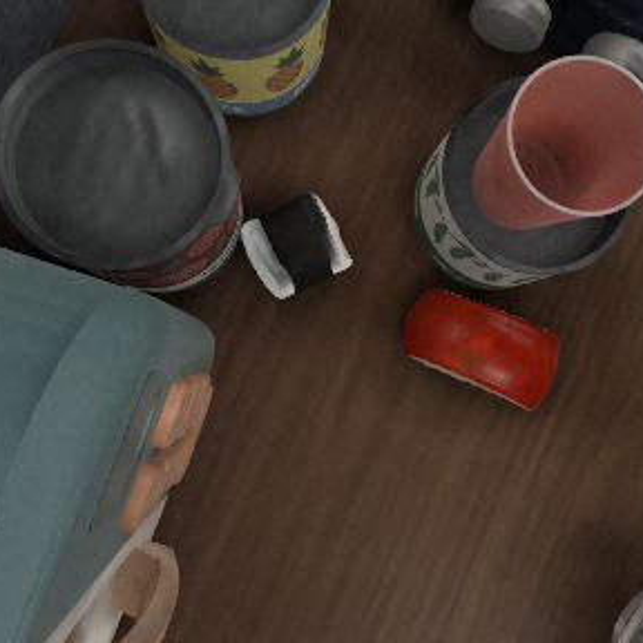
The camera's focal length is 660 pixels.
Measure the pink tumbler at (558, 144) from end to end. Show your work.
Real size ~ 4.4 cm
Edges: (506, 113), (642, 194)
Size in pixels = sqrt((642 - 506)**2 + (194 - 113)**2) = 158 px
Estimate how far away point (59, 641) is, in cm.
12.6
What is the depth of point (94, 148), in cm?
18.5
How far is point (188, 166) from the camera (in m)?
0.187
